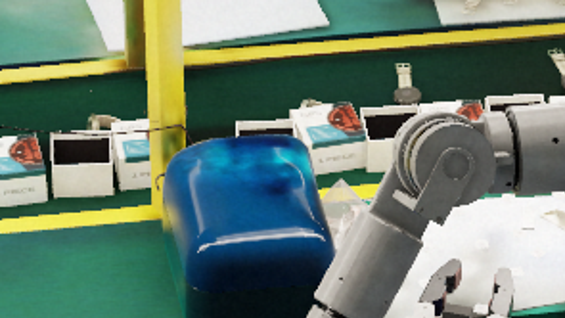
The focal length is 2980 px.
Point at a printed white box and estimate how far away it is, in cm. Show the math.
Position in the image: (336, 127)
Edge pixels: (324, 105), (334, 172)
Size in pixels = √((334 - 324)² + (172 - 105)²) = 68 px
Real size ≈ 11.4 cm
Distance from the camera = focal length · real size / size in pixels = 2980 · 11.4 / 68 = 499.6 cm
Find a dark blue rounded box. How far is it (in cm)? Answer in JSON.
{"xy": [255, 248], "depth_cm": 434.3}
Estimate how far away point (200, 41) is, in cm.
505.4
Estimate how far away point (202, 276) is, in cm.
435.0
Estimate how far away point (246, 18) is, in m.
5.115
